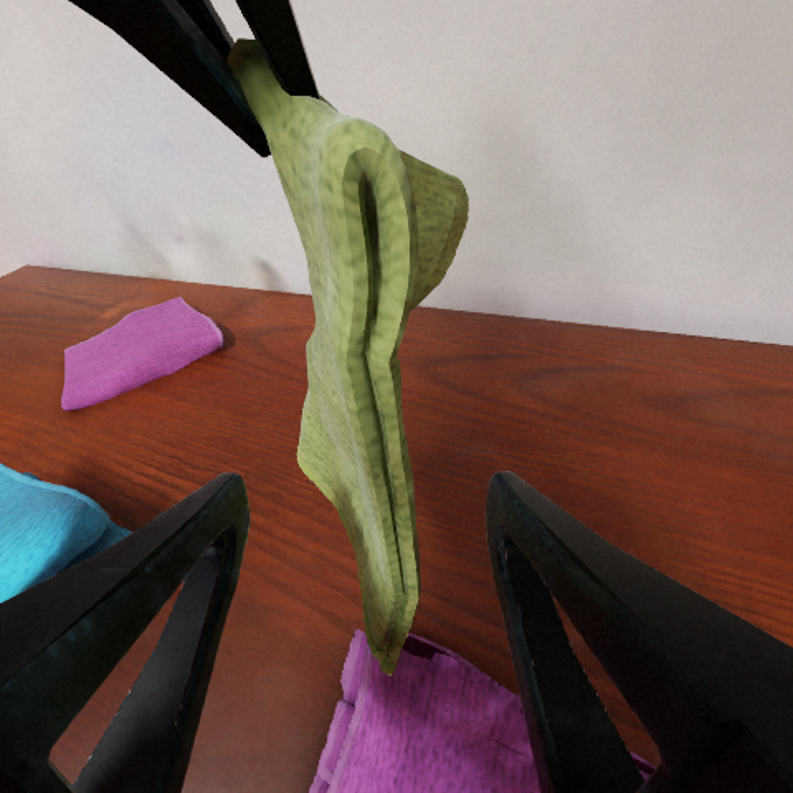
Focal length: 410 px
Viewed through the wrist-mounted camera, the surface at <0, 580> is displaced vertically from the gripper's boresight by 11.0 cm down.
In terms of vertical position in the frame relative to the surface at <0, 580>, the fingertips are further up.
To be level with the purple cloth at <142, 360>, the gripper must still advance 28.7 cm.
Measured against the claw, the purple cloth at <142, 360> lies left.
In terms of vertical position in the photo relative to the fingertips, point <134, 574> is further down.
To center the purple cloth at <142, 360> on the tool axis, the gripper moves 22.7 cm left and 10.4 cm down.
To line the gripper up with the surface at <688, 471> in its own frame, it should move 21.3 cm right and 11.2 cm down.
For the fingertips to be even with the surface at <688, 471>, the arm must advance 13.7 cm.
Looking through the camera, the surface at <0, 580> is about 20.0 cm away.
